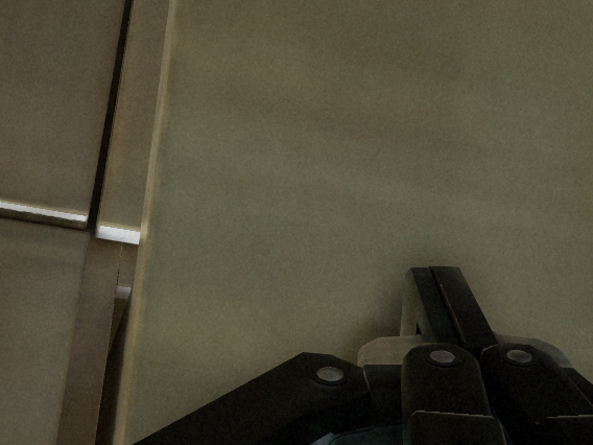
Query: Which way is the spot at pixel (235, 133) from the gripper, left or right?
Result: left
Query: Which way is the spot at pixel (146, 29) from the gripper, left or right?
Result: left
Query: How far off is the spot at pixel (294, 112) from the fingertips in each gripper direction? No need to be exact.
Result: left: 3 centimeters, then up: 3 centimeters, then forward: 4 centimeters
